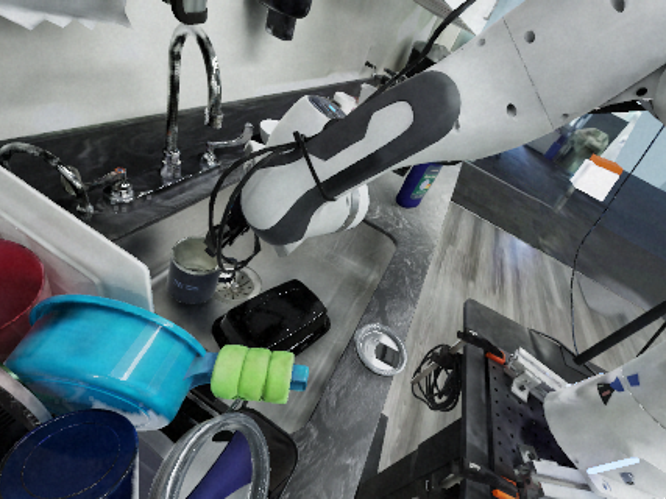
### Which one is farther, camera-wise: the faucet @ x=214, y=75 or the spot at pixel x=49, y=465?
faucet @ x=214, y=75

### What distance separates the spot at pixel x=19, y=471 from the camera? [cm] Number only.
16.3

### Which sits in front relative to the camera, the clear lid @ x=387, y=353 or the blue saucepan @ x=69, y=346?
blue saucepan

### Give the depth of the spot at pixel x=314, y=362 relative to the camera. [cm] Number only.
62.0

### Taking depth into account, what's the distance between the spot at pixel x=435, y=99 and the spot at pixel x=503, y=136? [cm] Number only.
7.2

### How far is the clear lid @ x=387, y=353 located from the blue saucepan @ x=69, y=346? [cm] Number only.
40.6

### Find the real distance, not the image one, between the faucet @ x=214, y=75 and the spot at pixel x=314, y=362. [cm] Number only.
50.5

